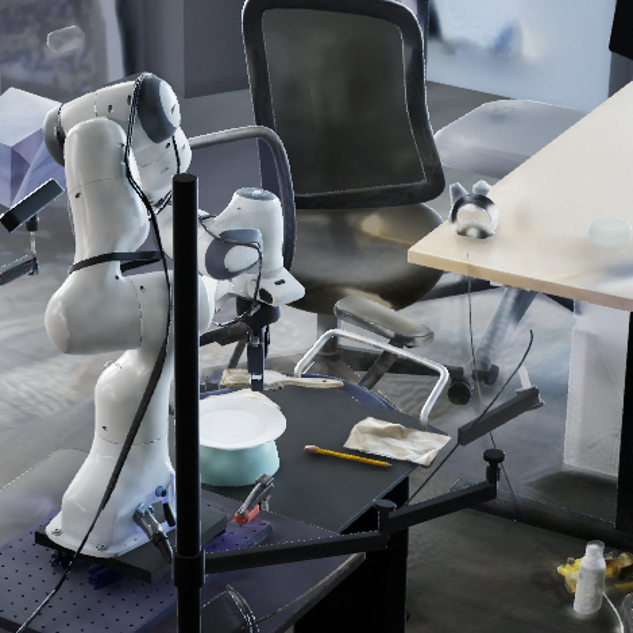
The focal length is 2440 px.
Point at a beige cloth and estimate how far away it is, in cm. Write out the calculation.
Position in the image: (412, 447)
Opposite edges: (351, 430), (438, 451)
Size in the image = sqrt((438 - 351)**2 + (451 - 430)**2) = 89 px
Actual size ~ 16.4 cm
Depth = focal length * actual size / size in the image = 2440 * 16.4 / 89 = 449.6 cm
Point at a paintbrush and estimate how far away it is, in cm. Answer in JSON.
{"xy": [276, 381], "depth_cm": 421.9}
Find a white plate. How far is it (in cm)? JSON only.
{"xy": [228, 423], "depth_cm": 422.3}
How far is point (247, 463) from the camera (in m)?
4.161
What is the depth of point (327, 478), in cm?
419.2
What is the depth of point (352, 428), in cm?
432.1
